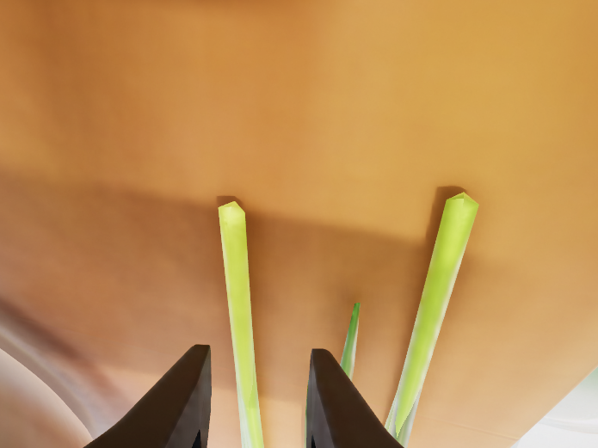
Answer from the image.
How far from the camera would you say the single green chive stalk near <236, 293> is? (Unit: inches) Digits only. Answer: 4.3
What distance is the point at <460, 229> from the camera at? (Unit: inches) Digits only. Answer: 3.2
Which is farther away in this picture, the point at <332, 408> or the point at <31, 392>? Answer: point at <31, 392>
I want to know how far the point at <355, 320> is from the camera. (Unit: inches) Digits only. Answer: 4.4
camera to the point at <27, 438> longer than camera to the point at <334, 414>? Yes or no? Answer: Yes
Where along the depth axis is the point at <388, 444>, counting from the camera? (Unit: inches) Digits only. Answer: 3.0
